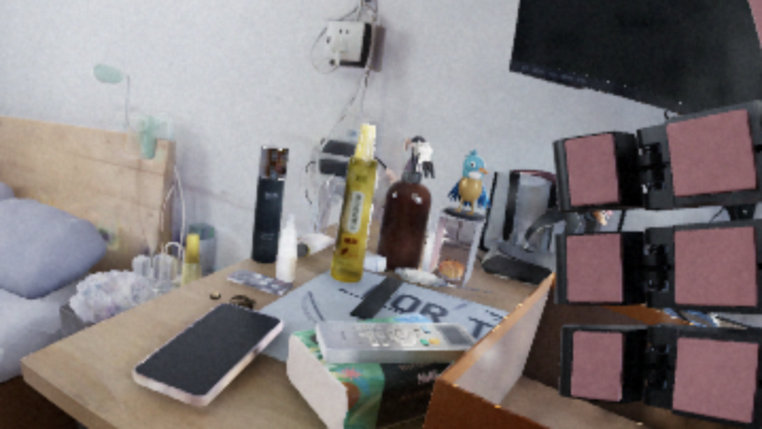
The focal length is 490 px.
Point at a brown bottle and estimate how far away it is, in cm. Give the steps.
Pixel: (410, 194)
Edges: (396, 269), (418, 140)
Size in pixels = sqrt((418 - 396)^2 + (269 - 140)^2) = 131 px
Actual size ≈ 20.2 cm
Depth = focal length * actual size / size in pixels = 490 * 20.2 / 131 = 75.6 cm
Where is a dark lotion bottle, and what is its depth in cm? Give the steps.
Pixel: (268, 217)
Edges: (264, 262), (271, 180)
Size in pixels = sqrt((271 - 264)^2 + (262 - 180)^2) = 82 px
Actual size ≈ 12.0 cm
Depth = focal length * actual size / size in pixels = 490 * 12.0 / 82 = 71.7 cm
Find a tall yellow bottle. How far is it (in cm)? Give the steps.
Pixel: (355, 228)
Edges: (344, 282), (365, 159)
Size in pixels = sqrt((365 - 344)^2 + (282 - 159)^2) = 125 px
Actual size ≈ 16.8 cm
Depth = focal length * actual size / size in pixels = 490 * 16.8 / 125 = 65.9 cm
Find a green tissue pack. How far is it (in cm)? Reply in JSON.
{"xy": [391, 387], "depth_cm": 36.2}
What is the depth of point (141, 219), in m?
1.28
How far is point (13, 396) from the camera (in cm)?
89.1
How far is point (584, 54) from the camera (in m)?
0.59
